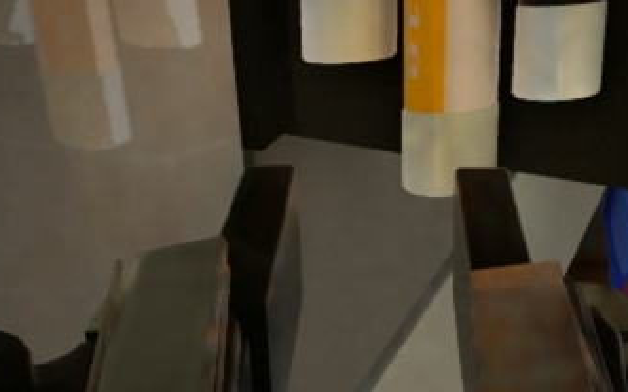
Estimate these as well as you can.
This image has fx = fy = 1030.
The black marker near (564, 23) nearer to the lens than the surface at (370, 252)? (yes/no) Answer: yes
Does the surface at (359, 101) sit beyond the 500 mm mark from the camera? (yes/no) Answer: no
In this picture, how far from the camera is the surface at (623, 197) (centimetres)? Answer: 87.8
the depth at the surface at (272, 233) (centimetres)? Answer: 12.2
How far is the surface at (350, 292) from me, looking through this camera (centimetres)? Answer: 26.2
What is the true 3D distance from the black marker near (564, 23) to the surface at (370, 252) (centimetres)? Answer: 12.2
